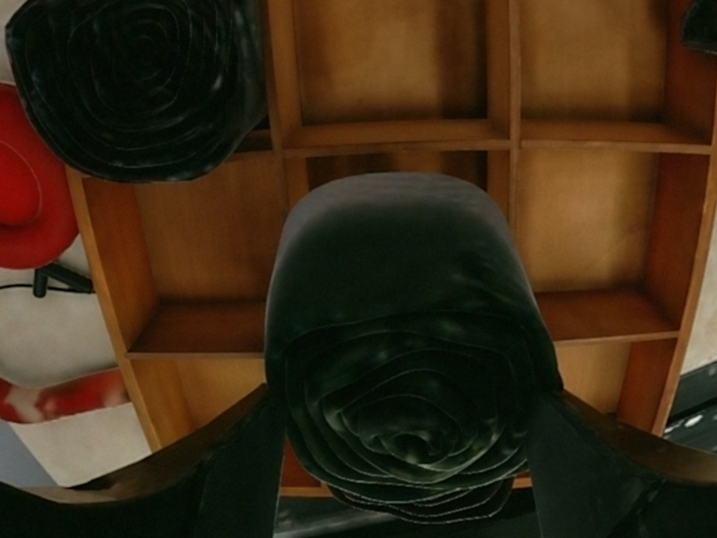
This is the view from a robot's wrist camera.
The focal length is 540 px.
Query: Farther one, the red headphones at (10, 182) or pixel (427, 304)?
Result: the red headphones at (10, 182)
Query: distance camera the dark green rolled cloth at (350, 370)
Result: 120 mm
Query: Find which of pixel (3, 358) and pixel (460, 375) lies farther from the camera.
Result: pixel (3, 358)
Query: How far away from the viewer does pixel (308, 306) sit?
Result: 120 mm
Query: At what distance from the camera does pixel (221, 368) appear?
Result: 283 mm
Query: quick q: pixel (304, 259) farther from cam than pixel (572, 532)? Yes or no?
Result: yes
